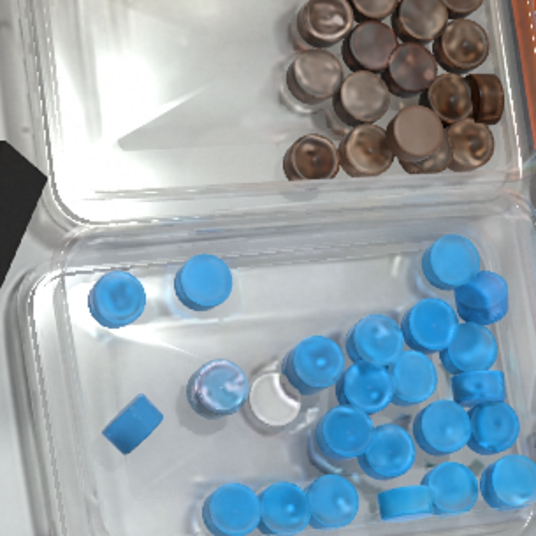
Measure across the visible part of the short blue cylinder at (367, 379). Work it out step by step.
True size ≈ 1.7 cm
Edge pixels: (357, 407), (374, 364)
Size in the image = sqrt((374 - 357)^2 + (407 - 364)^2) = 46 px
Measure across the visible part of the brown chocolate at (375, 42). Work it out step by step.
True size ≈ 2.0 cm
Edge pixels: (349, 68), (390, 28)
Size in the image = sqrt((390 - 349)^2 + (68 - 28)^2) = 57 px
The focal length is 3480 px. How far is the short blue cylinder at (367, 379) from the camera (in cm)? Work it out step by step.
Distance from the camera = focal length * true size / size in the image = 3480 * 1.7 / 46 = 128.6 cm
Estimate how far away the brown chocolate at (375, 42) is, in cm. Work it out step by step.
Distance from the camera = focal length * true size / size in the image = 3480 * 2.0 / 57 = 122.1 cm
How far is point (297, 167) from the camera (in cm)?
121.6
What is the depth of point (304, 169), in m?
1.218
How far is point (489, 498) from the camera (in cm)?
121.1
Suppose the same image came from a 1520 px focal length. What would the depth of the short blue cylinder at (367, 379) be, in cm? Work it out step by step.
Distance from the camera = focal length * true size / size in the image = 1520 * 1.7 / 46 = 56.2 cm
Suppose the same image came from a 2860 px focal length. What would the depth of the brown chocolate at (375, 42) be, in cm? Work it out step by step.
Distance from the camera = focal length * true size / size in the image = 2860 * 2.0 / 57 = 100.4 cm
